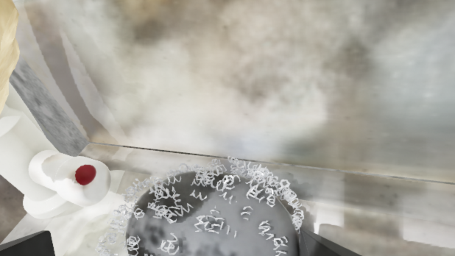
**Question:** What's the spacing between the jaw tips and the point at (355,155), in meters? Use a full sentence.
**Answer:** The point at (355,155) lies roughly 0.099 meters from the fingertips.

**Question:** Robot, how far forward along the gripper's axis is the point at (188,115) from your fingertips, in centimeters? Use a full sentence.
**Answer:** Along where the gripper points, the separation between its tips and the point at (188,115) is 7.4 centimeters.

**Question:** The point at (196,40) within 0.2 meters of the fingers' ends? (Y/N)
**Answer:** Y

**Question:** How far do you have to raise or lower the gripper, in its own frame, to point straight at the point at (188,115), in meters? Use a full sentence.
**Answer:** The up/down move of the end effector in its own frame that lines it up with the point at (188,115) is 0.036 meters up.

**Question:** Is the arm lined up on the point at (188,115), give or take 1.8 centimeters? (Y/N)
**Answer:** N

